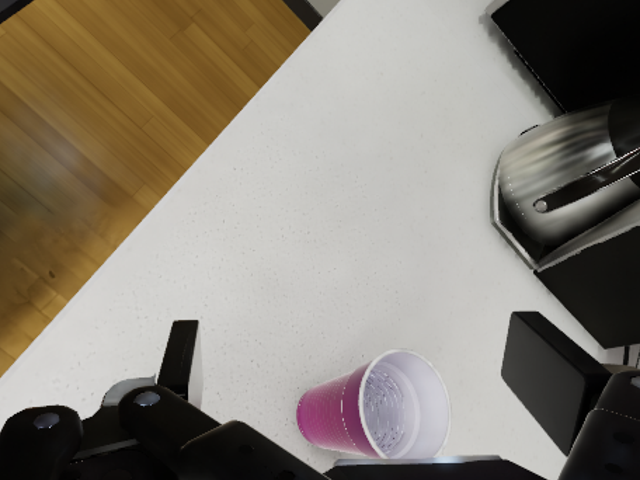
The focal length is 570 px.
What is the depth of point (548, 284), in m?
0.725
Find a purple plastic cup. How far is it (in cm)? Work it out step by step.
Pixel: (382, 397)
Opposite edges: (297, 403), (450, 403)
Size in pixels = 450 - 297 = 153 px
Physical size ≈ 13.2 cm
Depth = focal length × physical size / size in pixels = 570 × 13.2 / 153 = 49.2 cm
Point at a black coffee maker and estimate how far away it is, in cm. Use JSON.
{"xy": [622, 296], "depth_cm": 68.0}
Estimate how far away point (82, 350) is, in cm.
44.8
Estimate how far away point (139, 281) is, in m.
0.483
